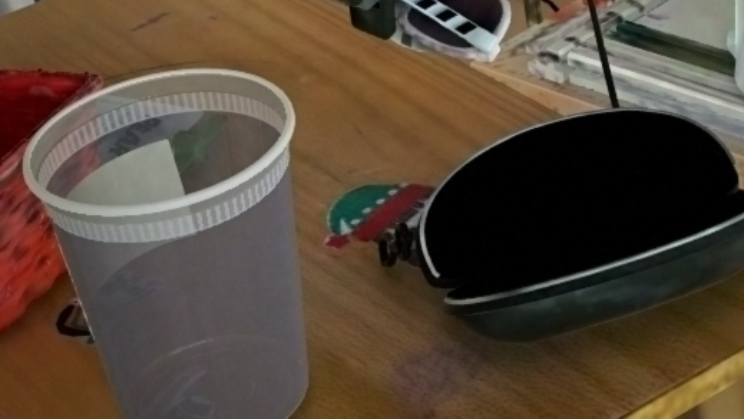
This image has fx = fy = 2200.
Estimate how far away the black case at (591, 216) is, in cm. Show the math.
Actual span ≈ 16.5 cm
Opposite edges: (421, 269), (736, 172)
Apparent span = sqrt((736 - 421)^2 + (269 - 172)^2) = 330 px
Distance = focal length * actual span / apparent span = 2200 * 16.5 / 330 = 110.0 cm
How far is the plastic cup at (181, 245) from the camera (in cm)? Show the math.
Actual span ≈ 10.0 cm
Opposite edges: (61, 252), (296, 240)
Apparent span = sqrt((296 - 61)^2 + (252 - 240)^2) = 235 px
Distance = focal length * actual span / apparent span = 2200 * 10.0 / 235 = 93.6 cm
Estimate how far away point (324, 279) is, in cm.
108.3
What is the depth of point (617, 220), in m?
1.02
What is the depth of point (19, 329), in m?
1.08
